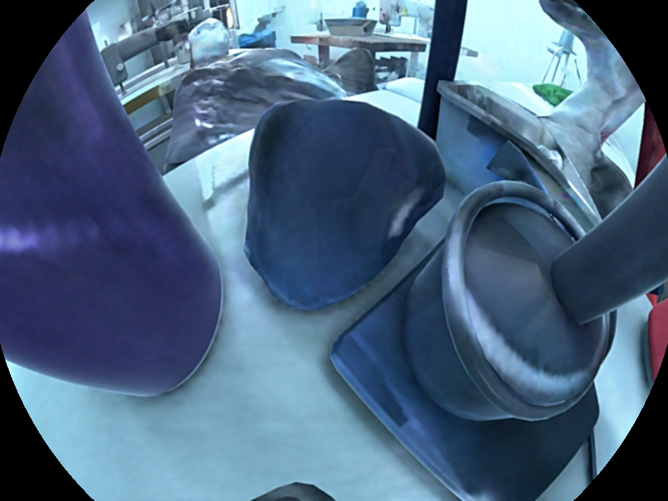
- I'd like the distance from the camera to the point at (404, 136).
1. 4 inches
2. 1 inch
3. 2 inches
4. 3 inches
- 4. 3 inches
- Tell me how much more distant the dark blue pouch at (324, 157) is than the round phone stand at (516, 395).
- 1 inch.
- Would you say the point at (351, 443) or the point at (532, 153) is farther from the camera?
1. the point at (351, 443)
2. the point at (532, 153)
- 2. the point at (532, 153)
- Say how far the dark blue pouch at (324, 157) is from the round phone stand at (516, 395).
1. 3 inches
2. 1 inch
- 1. 3 inches
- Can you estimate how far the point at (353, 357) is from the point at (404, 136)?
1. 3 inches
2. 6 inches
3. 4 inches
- 1. 3 inches
